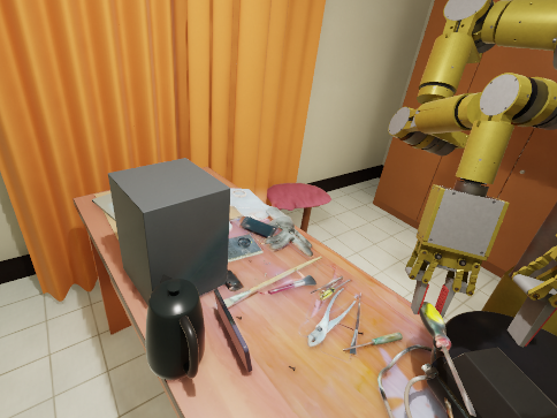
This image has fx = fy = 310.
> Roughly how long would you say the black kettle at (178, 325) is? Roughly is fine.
18 centimeters
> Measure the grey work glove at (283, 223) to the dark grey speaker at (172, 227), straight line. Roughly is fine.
49 centimeters
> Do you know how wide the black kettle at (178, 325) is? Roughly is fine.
11 centimeters
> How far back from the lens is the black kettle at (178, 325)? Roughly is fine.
53 centimeters
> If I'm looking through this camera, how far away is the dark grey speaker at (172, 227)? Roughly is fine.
61 centimeters
